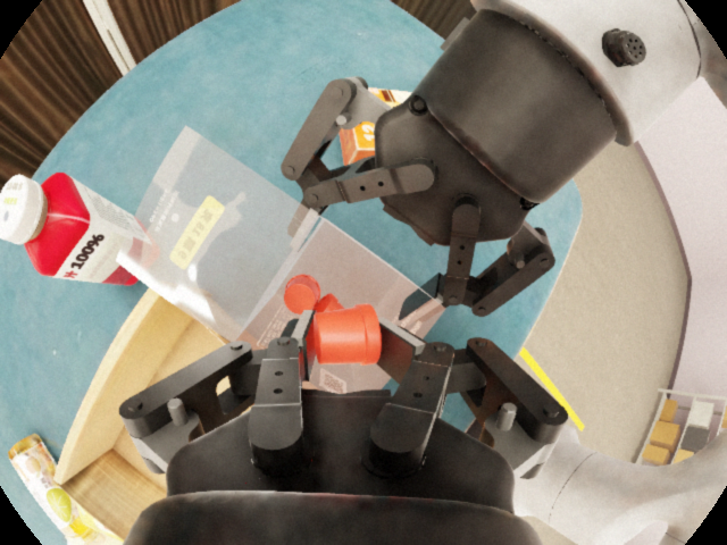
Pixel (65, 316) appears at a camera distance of 8.5 inches.
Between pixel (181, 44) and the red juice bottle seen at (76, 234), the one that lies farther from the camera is pixel (181, 44).
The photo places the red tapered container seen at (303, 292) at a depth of 8.5 inches.
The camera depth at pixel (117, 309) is 9.4 inches.
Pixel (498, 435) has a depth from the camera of 2.7 inches.
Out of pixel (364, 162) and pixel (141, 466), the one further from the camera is pixel (141, 466).
